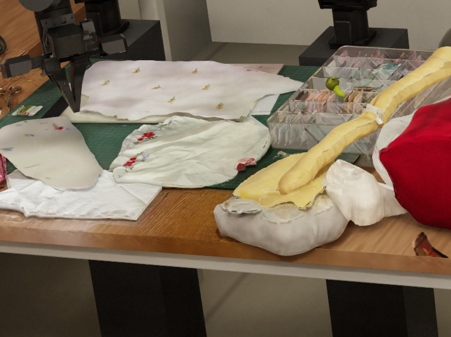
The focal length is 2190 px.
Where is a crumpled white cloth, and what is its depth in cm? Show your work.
Location: (350, 180)
Endpoints: (323, 176), (392, 215)
Span in the image = √((392 - 323)² + (215 - 176)²) = 79 px
Actual span ≈ 11.1 cm
Distance from the camera = focal length × actual span / span in the image = 2190 × 11.1 / 79 = 307.7 cm
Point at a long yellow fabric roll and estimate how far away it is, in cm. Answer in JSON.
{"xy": [436, 73], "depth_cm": 323.1}
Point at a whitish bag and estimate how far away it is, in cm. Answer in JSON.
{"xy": [255, 220], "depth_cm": 290.9}
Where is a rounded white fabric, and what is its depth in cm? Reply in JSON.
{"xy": [157, 151], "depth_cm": 324.3}
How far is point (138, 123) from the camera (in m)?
3.373
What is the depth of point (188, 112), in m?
3.372
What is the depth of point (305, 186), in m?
2.957
